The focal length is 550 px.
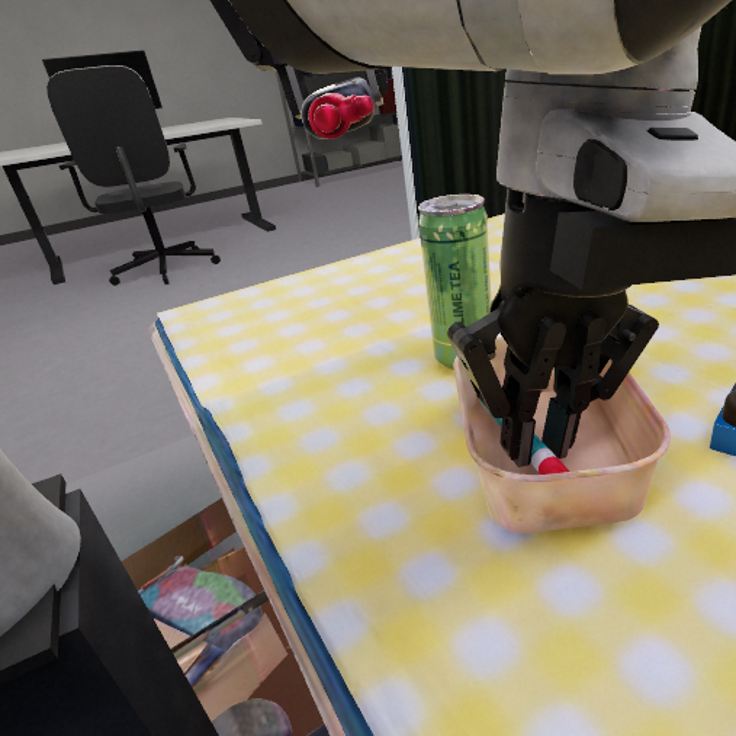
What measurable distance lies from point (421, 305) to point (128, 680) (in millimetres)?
442

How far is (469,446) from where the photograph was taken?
314 millimetres

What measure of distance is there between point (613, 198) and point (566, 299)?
94mm

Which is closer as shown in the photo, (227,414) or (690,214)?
(690,214)

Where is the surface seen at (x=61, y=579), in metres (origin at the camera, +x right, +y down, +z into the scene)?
(-0.181, 0.128, 0.351)

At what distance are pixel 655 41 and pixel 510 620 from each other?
253 mm

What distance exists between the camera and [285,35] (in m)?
0.208

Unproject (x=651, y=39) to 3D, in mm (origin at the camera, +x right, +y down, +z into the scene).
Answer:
(84, -97, 155)

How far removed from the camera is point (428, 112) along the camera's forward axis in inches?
43.05

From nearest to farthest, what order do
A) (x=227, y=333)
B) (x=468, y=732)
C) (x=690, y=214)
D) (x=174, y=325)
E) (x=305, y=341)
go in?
(x=690, y=214), (x=468, y=732), (x=305, y=341), (x=227, y=333), (x=174, y=325)

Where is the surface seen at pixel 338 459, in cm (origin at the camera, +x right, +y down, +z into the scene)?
(-2.0, 6.9, 41.3)

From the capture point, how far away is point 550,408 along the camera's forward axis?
0.354m

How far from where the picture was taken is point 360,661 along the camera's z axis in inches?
10.57

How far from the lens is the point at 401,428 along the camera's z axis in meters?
0.433

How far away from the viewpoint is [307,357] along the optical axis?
0.569 m

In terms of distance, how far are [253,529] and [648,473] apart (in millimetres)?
246

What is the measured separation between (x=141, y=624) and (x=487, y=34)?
48.1 cm

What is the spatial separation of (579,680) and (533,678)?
0.068 feet

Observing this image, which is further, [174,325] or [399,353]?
[174,325]

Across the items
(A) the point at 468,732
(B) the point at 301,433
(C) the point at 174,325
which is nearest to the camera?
(A) the point at 468,732

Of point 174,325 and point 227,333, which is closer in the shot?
point 227,333

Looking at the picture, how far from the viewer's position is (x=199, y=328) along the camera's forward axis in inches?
26.85

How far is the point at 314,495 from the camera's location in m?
0.382
